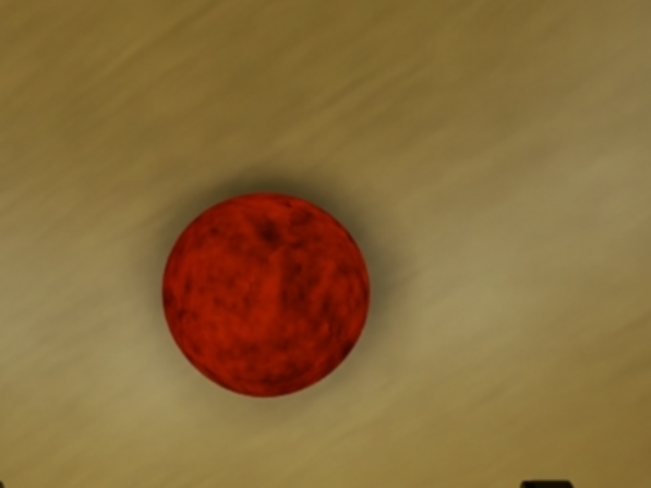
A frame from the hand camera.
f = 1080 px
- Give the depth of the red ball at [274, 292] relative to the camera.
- 210 millimetres
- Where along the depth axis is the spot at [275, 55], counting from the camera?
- 227 millimetres
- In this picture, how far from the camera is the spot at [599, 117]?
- 237 millimetres
